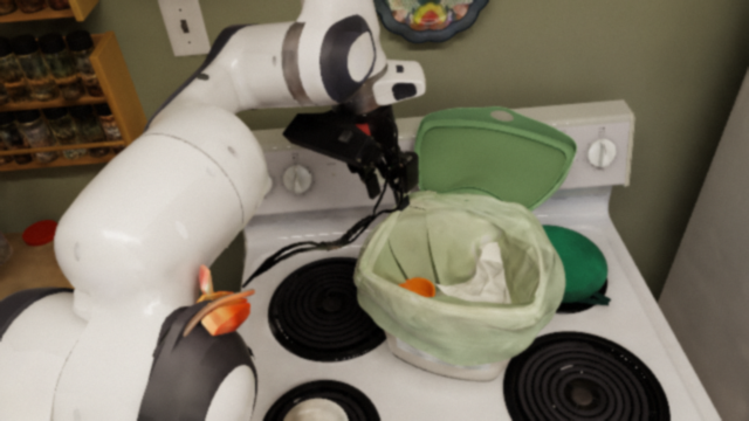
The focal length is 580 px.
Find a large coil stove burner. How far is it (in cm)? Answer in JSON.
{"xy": [584, 399], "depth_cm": 89.9}
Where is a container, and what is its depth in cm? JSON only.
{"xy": [444, 226], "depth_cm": 92.9}
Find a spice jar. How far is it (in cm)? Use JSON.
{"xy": [57, 111], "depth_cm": 107.4}
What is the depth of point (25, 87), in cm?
104.0
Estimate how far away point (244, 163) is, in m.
0.463
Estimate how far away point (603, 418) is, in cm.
87.3
